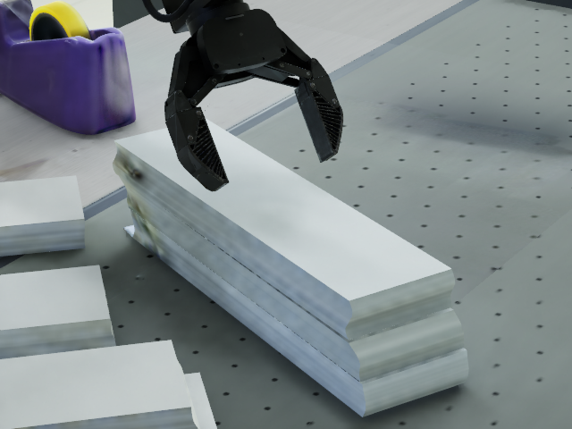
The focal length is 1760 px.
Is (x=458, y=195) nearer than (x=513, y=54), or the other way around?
(x=458, y=195)

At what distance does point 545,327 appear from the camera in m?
1.524

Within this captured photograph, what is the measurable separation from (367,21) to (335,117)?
2.389ft

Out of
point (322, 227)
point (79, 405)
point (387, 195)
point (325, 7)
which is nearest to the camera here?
point (79, 405)

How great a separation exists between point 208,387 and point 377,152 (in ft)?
1.663

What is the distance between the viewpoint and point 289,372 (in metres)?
1.456

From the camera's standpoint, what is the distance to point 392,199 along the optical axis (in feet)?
5.776

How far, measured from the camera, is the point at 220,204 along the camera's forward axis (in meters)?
1.527

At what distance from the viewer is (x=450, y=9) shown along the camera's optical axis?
7.546ft

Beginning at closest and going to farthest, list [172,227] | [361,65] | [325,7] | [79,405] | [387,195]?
1. [79,405]
2. [172,227]
3. [387,195]
4. [361,65]
5. [325,7]

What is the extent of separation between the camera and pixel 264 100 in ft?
6.592

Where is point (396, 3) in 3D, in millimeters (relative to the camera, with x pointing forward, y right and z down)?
(2323, 145, -278)

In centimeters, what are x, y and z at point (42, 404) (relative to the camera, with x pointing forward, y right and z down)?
(129.1, -17.8, 13.9)

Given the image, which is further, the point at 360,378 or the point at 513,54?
the point at 513,54

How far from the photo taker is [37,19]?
1.959 metres

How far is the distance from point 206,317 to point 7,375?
0.838 feet

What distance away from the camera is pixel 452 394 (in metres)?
1.424

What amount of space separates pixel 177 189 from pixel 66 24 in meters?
0.416

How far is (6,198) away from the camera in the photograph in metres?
1.691

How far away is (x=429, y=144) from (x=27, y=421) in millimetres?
740

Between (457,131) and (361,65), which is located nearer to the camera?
(457,131)

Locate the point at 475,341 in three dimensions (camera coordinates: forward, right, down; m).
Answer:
(1.502, 0.162, 0.108)

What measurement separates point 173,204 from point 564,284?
0.360 meters
